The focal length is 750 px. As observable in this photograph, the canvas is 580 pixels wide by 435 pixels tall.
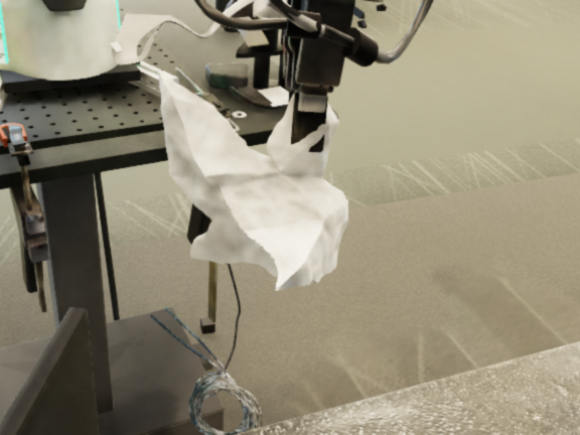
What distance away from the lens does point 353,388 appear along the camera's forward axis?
171.9cm

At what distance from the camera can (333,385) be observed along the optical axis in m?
1.723

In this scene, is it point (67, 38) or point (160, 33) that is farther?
point (160, 33)

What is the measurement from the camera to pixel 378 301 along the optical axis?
6.547 ft

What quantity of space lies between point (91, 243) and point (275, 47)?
18.78 inches

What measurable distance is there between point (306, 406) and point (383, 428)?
1.204m

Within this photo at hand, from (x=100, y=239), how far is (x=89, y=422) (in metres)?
1.304

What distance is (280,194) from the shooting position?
1.610 ft

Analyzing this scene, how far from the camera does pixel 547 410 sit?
0.515 meters

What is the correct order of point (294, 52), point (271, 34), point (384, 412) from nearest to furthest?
point (294, 52)
point (384, 412)
point (271, 34)

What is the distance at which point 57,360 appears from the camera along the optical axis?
0.779 meters

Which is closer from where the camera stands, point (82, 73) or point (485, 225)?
point (82, 73)

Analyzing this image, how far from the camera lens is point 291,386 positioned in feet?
5.613

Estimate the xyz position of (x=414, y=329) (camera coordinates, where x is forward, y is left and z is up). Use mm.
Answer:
(1908, -318, -287)

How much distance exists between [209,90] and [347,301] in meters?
1.054

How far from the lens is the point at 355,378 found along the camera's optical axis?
5.732ft

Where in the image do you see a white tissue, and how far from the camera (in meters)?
[216,174], 0.468 meters

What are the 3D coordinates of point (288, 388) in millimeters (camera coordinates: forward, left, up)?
(1705, 3, -388)
